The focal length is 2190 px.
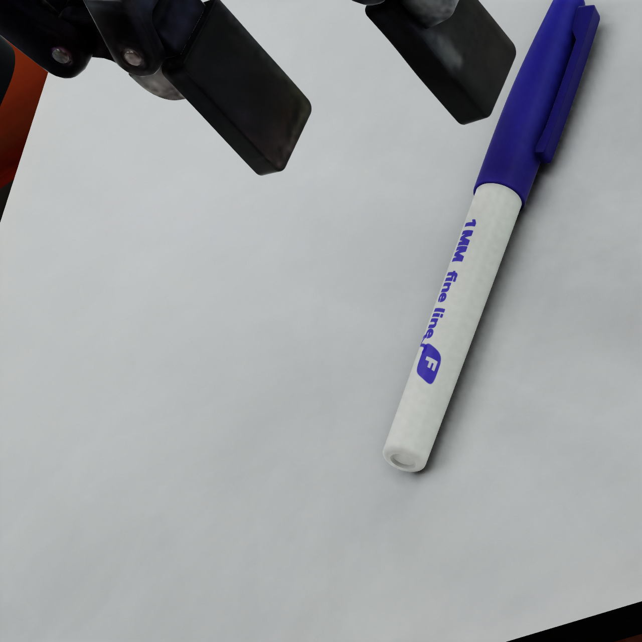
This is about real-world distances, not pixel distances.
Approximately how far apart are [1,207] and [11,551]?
1732 mm

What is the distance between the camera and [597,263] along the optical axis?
1.593 ft

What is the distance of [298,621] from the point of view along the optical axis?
0.475 metres

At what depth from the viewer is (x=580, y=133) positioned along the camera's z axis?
52.1cm

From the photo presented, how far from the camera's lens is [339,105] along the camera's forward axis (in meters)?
0.603

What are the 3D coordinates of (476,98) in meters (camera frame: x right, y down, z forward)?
(0.032, -0.046, 0.457)

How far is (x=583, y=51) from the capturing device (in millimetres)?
532

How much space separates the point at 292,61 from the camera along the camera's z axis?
63.6 centimetres

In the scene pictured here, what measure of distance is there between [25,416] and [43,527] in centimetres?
5.1

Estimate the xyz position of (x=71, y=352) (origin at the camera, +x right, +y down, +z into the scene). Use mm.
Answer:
(-70, 9, 614)

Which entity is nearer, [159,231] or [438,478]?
[438,478]

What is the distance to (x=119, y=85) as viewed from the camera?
702 millimetres

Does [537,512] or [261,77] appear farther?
[261,77]

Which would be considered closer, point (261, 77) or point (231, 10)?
point (261, 77)

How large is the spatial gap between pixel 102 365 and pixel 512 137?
5.67 inches

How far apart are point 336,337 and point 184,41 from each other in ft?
0.290

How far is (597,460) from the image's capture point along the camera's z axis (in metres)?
0.445
